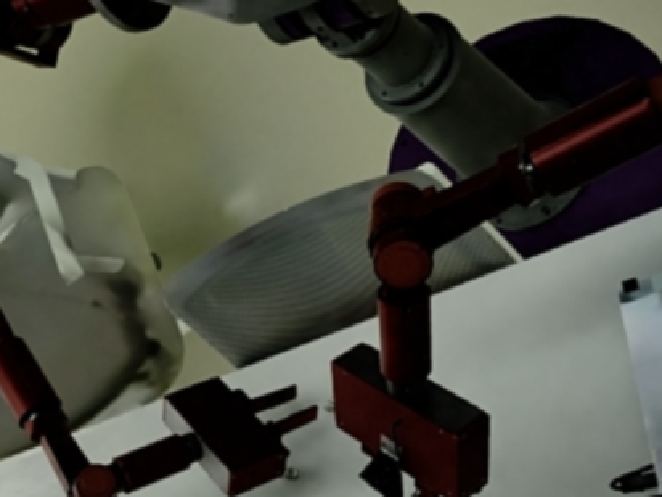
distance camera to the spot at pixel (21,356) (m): 1.4
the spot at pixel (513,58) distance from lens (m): 2.0
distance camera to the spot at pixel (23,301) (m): 2.3
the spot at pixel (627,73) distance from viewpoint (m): 1.9
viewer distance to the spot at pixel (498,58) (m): 2.0
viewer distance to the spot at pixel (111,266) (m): 2.2
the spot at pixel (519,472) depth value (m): 1.3
